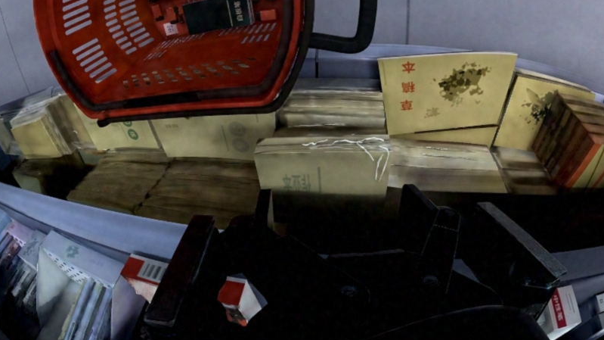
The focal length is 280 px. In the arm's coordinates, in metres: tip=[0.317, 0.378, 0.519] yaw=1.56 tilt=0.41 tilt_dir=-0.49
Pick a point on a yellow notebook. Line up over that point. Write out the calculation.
Yellow notebook: pixel (418, 106)
Where the gripper would land: (343, 26)
Error right in the image ~ 0.151 m
Error up in the image ~ -0.099 m
Image right, in the arm's axes = (cos(yaw), sin(yaw)) = (cos(1.56), sin(1.56)) = (0.011, 1.000)
Image up, in the arm's axes = (-sin(yaw), cos(yaw)) = (-1.000, 0.011)
Move = error right * image right + error up * image up = 0.151 * (0.011, 1.000) + (-0.099) * (-1.000, 0.011) = (0.101, 0.150) m
New position = tip + move = (0.317, 0.378) + (0.101, 0.150) = (0.418, 0.528) m
Distance to move = sqrt(0.101**2 + 0.150**2) = 0.181 m
Lined up before the move (within 0.02 m)? 0.181 >= 0.02, so no
